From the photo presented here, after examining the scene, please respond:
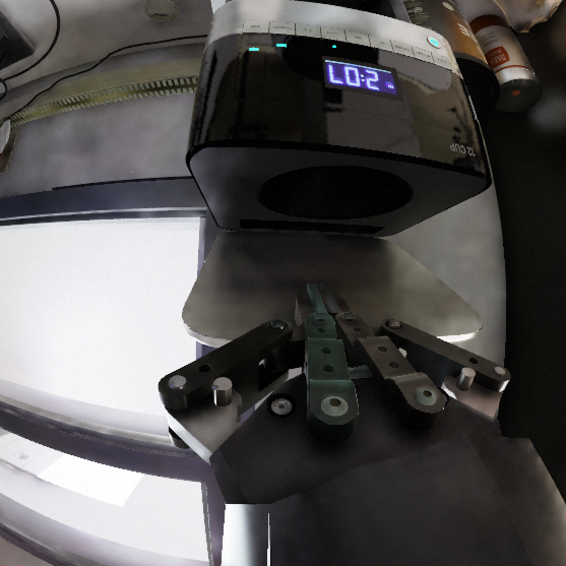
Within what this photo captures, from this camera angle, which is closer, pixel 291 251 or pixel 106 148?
pixel 291 251

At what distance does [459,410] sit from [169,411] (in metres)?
0.09

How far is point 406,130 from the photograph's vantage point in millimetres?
141

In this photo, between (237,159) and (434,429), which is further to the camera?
(237,159)

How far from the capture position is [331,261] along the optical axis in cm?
26.0

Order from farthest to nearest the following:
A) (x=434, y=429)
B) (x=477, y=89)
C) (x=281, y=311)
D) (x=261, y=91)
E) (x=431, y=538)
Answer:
(x=477, y=89) > (x=281, y=311) > (x=261, y=91) > (x=434, y=429) > (x=431, y=538)

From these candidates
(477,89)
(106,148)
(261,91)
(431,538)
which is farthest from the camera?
(106,148)

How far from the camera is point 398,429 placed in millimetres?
70

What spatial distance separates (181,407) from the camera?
78 mm

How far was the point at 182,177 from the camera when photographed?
50.5 cm

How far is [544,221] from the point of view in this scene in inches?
12.76

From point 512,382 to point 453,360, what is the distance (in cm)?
45.5

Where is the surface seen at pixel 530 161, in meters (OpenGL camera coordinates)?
(0.393, 0.183, -0.332)

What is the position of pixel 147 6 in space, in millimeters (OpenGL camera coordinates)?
(-262, 544, -370)

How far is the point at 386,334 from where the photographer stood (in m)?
0.12

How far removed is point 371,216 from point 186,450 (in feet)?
1.69

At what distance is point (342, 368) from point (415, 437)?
1.15 inches

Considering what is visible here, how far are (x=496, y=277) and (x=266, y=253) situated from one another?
40.8 cm

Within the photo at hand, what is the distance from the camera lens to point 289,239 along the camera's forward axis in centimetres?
31.3

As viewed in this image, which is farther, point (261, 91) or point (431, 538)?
point (261, 91)

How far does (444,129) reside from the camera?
5.70 inches

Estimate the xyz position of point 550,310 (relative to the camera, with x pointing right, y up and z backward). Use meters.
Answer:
(0.389, -0.046, -0.317)

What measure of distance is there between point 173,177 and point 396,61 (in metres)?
0.46
